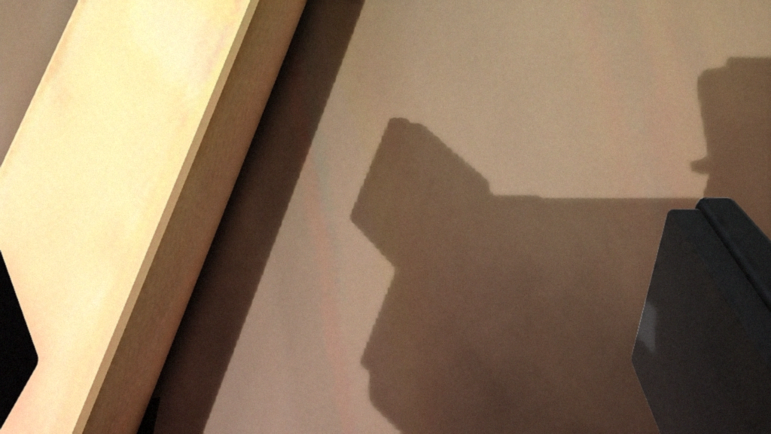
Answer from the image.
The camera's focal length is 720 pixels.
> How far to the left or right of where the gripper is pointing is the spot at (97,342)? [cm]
left: 4.4
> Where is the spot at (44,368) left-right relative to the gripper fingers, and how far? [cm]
left: 5.3
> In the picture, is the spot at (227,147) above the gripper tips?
yes
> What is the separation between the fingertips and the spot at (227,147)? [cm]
7.8
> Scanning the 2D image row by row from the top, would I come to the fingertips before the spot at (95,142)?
no
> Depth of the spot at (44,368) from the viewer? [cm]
12.5
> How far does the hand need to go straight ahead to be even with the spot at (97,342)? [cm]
2.9
